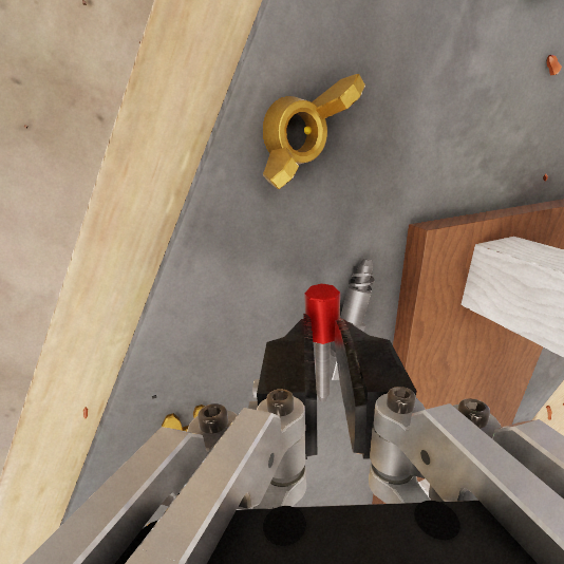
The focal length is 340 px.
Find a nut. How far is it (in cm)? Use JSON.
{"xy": [315, 121], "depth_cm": 12.3}
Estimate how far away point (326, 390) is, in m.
0.15
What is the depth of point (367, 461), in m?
0.27
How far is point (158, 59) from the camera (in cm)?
10.8
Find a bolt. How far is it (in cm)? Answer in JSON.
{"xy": [363, 275], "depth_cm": 16.5}
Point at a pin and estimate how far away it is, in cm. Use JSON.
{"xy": [323, 327], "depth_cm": 12.5}
